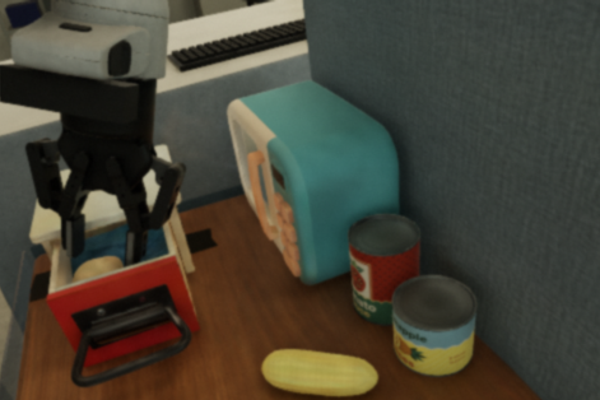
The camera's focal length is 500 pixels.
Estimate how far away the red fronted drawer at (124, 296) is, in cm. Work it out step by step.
Physical size ≈ 11.4 cm
Opposite edges: (56, 318), (185, 278)
Apparent size = √((185 − 56)² + (318 − 278)²) = 135 px
Depth = focal length × physical size ÷ apparent size = 500 × 11.4 ÷ 135 = 42.2 cm
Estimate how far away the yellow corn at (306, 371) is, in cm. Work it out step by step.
Physical size ≈ 9.1 cm
Opposite edges: (262, 367), (378, 379)
Apparent size = √((378 − 262)² + (379 − 367)²) = 117 px
Depth = focal length × physical size ÷ apparent size = 500 × 9.1 ÷ 117 = 38.9 cm
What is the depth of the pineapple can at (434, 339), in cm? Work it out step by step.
Physical size ≈ 8.2 cm
Opposite edges: (434, 275), (434, 376)
Apparent size = 376 − 275 = 101 px
Depth = focal length × physical size ÷ apparent size = 500 × 8.2 ÷ 101 = 40.6 cm
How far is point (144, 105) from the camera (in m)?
0.407
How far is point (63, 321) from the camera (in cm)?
43.5
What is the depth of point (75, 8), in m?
0.358
